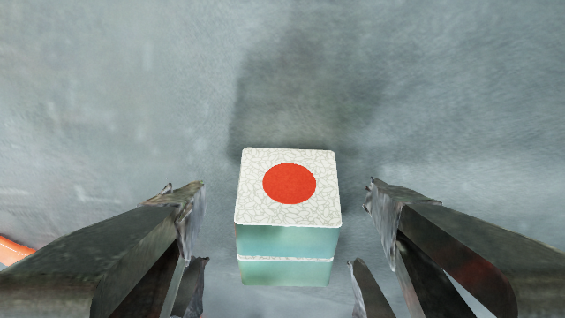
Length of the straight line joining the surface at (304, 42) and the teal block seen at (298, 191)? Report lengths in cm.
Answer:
5.1
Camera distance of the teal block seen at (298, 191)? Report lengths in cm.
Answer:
14.0
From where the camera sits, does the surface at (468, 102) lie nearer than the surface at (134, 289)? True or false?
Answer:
False
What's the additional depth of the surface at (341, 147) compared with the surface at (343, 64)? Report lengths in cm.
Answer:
2.8
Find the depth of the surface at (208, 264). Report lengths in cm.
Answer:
22.6
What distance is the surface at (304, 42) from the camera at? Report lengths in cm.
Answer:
12.2
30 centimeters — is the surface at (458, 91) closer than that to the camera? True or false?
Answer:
True
